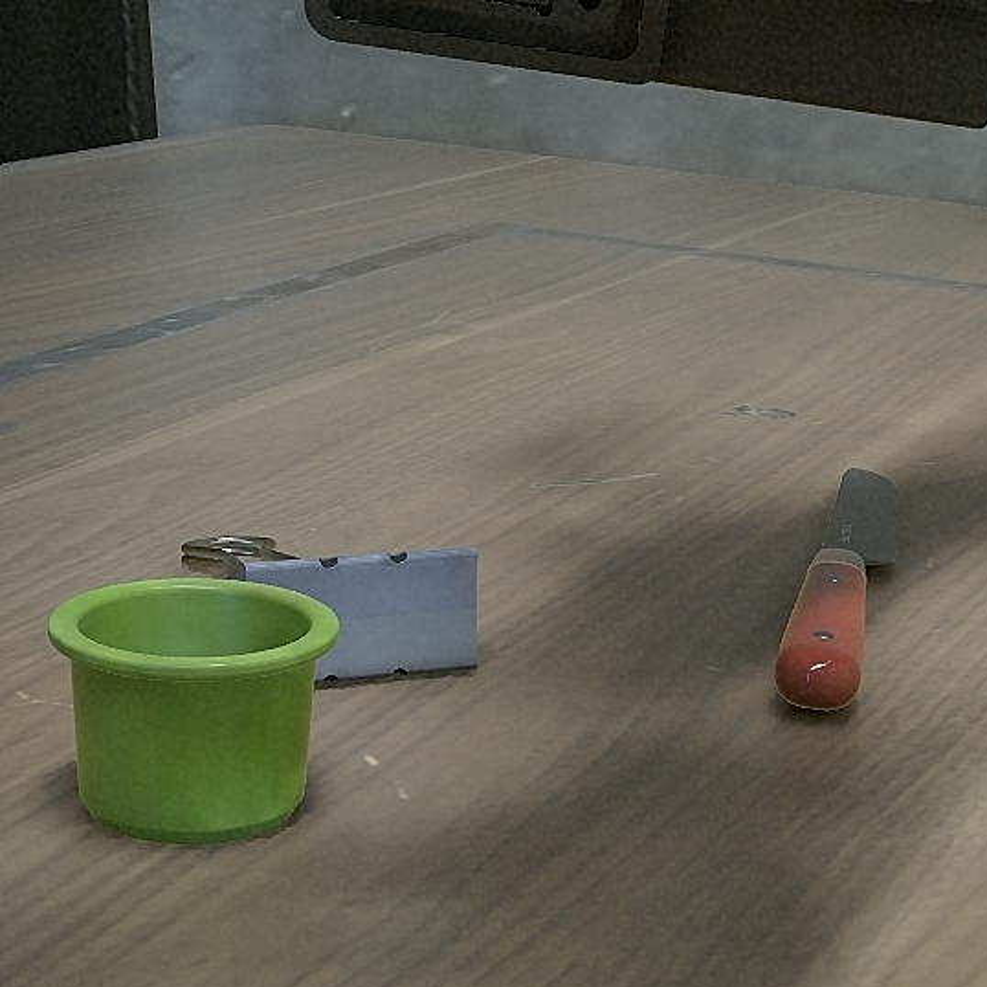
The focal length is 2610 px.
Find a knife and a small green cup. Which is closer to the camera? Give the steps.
Knife: at (833, 630), depth ≈ 55.1 cm
Small green cup: at (211, 712), depth ≈ 44.6 cm
Depths: 44.6 < 55.1
Closer: small green cup
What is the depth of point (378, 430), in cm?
75.5
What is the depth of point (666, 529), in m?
0.672
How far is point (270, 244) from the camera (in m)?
1.042
